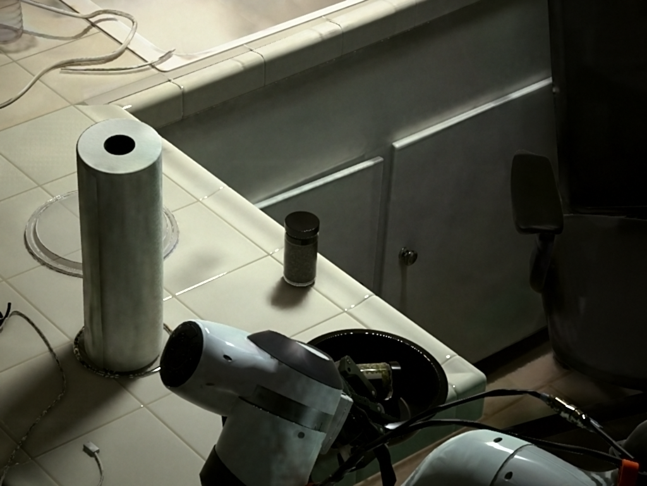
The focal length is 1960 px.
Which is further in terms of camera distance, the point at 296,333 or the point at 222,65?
the point at 222,65

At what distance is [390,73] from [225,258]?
2.448 feet

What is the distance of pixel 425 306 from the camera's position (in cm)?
354.1

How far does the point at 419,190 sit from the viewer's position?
3367 millimetres

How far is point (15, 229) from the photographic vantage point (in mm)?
2583

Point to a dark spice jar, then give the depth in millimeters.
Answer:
[303, 258], 2472 millimeters

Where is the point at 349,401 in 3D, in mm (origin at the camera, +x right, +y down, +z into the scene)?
(26, 159, 1977)

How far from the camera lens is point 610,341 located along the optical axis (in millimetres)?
3150

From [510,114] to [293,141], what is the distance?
0.498 meters

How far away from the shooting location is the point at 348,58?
10.193 ft

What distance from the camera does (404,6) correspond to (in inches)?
123.05

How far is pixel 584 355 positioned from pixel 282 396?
52.80 inches

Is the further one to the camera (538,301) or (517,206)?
(538,301)

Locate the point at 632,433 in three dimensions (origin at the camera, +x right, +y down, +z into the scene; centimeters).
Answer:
(27.5, 17.0, 174.8)

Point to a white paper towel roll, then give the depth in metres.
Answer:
[134, 327], 2.310 metres

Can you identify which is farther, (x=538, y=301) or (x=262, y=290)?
(x=538, y=301)

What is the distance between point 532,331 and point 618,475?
2.098 metres

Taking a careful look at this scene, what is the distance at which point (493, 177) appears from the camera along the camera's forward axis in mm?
3489

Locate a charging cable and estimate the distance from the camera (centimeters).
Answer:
[2, 321], 241.0 centimeters

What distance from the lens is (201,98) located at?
2.925m

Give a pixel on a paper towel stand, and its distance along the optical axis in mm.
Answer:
[75,347], 2379 mm
